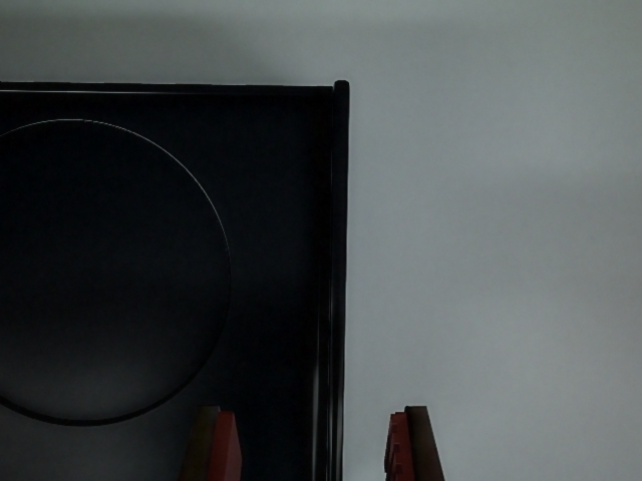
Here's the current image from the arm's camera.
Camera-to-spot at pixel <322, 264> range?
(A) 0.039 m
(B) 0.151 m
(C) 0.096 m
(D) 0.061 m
(B) 0.151 m
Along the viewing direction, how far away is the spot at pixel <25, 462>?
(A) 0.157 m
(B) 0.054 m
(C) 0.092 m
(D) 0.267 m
(A) 0.157 m
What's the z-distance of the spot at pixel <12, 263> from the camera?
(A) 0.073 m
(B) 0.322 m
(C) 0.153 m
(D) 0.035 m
(C) 0.153 m
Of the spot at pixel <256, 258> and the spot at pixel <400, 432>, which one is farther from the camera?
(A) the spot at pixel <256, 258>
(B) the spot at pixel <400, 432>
(A) the spot at pixel <256, 258>
